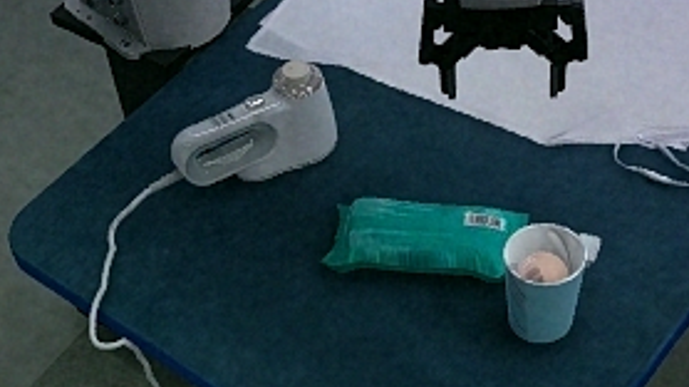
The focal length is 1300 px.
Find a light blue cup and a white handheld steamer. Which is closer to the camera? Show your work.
Light blue cup: at (526, 308), depth ≈ 125.0 cm
White handheld steamer: at (268, 145), depth ≈ 145.4 cm
Depths: 125.0 < 145.4
Closer to the camera: light blue cup
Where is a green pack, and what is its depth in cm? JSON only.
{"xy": [439, 226], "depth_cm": 135.2}
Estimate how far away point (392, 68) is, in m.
1.559
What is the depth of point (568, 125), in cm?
146.8
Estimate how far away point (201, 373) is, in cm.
132.4
